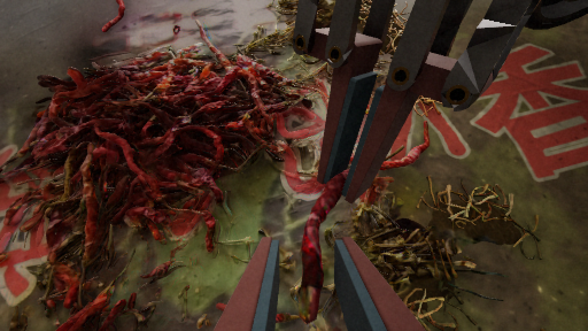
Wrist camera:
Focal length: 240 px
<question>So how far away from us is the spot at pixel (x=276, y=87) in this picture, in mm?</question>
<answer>329 mm.</answer>
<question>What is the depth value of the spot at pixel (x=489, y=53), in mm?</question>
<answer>67 mm.</answer>
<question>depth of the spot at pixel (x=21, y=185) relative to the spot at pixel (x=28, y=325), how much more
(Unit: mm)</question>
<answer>59 mm.</answer>
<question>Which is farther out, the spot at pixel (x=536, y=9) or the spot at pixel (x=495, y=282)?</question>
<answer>The spot at pixel (x=536, y=9).</answer>
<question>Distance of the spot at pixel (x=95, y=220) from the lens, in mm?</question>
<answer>261 mm.</answer>
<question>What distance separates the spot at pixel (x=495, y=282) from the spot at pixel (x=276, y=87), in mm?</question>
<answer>323 mm.</answer>
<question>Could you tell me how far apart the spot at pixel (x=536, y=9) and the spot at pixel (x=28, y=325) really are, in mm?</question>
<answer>673 mm.</answer>
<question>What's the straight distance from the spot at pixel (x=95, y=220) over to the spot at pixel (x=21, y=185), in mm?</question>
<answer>123 mm.</answer>
